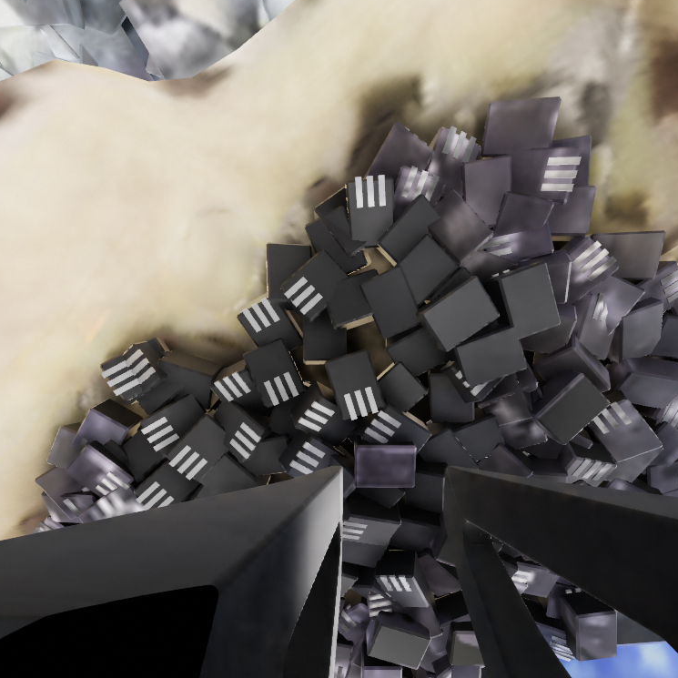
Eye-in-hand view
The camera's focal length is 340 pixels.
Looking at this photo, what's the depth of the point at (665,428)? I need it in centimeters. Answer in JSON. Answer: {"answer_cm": 9.9}
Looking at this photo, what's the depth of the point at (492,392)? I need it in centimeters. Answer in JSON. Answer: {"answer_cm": 9.5}
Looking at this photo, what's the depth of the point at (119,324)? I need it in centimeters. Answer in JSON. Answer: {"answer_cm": 11.2}
